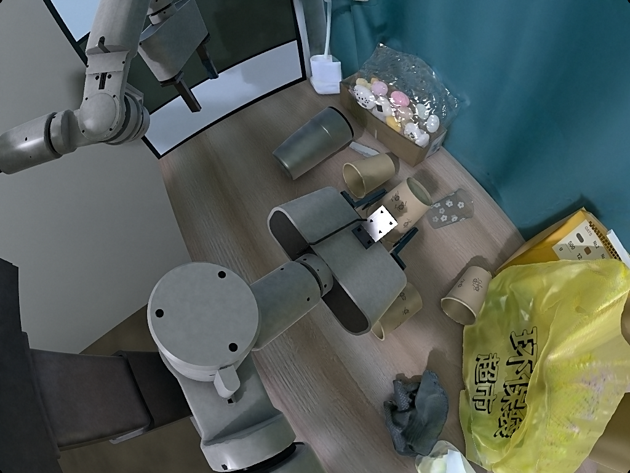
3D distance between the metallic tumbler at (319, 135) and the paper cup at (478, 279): 39 cm
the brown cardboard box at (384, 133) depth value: 53 cm
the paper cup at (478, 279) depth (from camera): 38 cm
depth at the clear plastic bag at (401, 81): 46 cm
